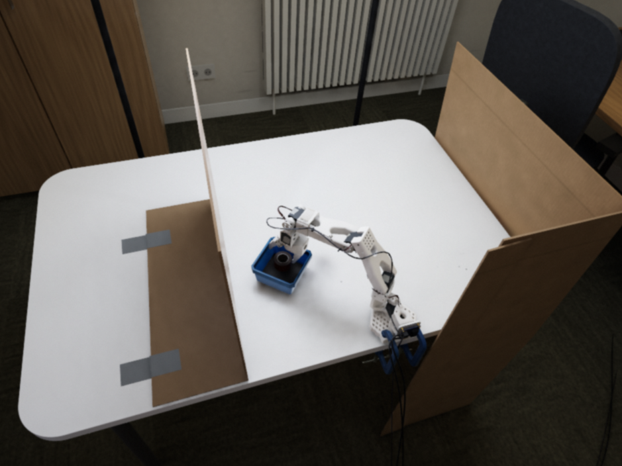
is the camera less than 130 centimetres away from the spot at pixel (263, 30)
(Y/N)
Answer: N
how far between the brown cardboard divider at (205, 320) and the cardboard wall at (523, 163)
Give it in cm. Just the number.
Answer: 84.5
For this image, determine the depth of the brown cardboard divider at (205, 320). Give it in cm. Just the number.
Answer: 99.7
Find the distance between the cardboard wall at (523, 163) and the camera. Give it in cm. Just the number.
Answer: 109.7
How much more depth does the spot at pixel (216, 124) have than the spot at pixel (51, 294) in cm? Just the number.
Answer: 163.1
Using depth, how far is the spot at pixel (430, 150) from the spot at pixel (77, 205) in cm? Just the number.
Answer: 105.6
